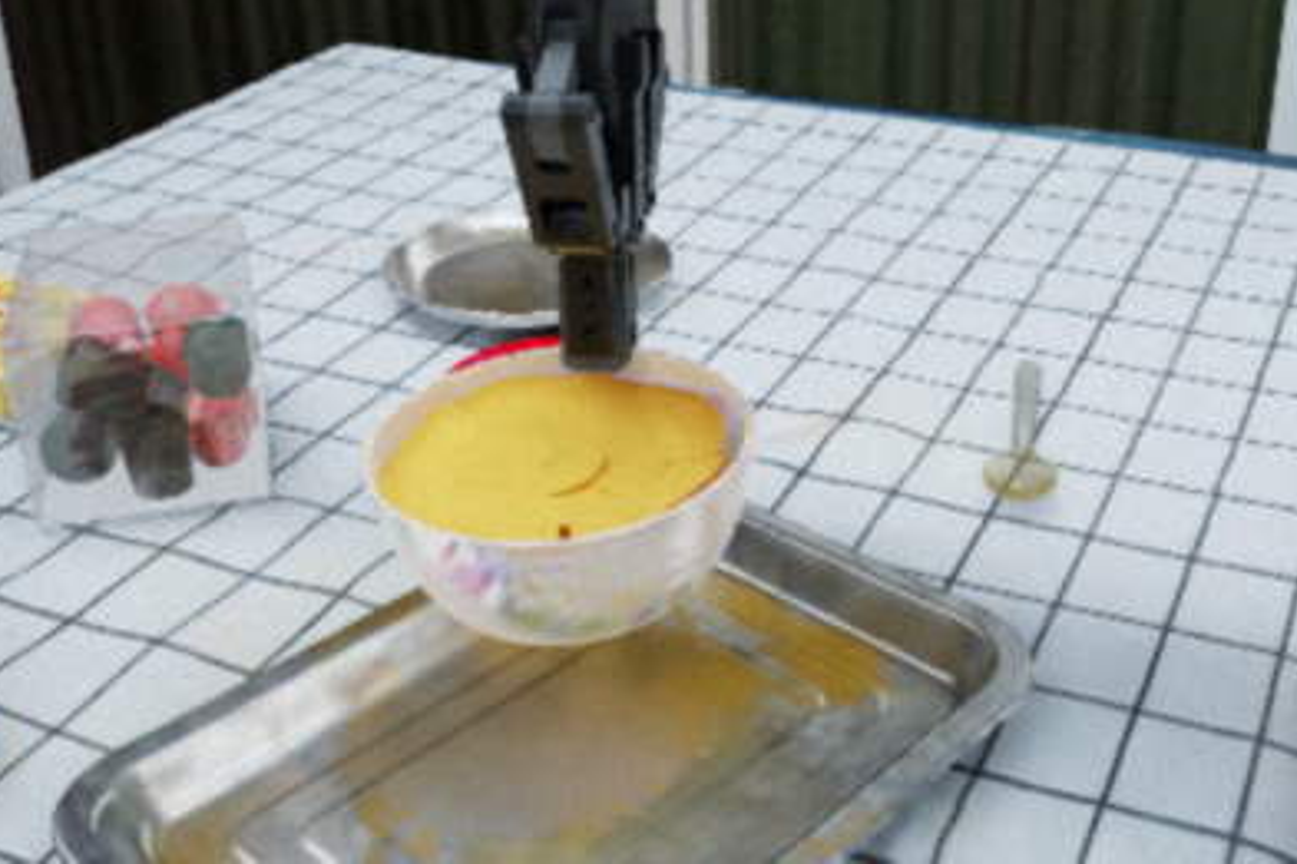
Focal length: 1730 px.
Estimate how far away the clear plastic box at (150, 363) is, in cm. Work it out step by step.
True span ≈ 9.3 cm
Edge pixels: (7, 383), (261, 348)
Span in pixels = √((261 - 7)² + (383 - 348)²) = 256 px
Distance from the camera = focal length · true span / span in pixels = 1730 · 9.3 / 256 = 62.8 cm
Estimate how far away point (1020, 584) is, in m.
0.611
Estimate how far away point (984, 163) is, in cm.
99.9
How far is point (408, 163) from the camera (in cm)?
99.5
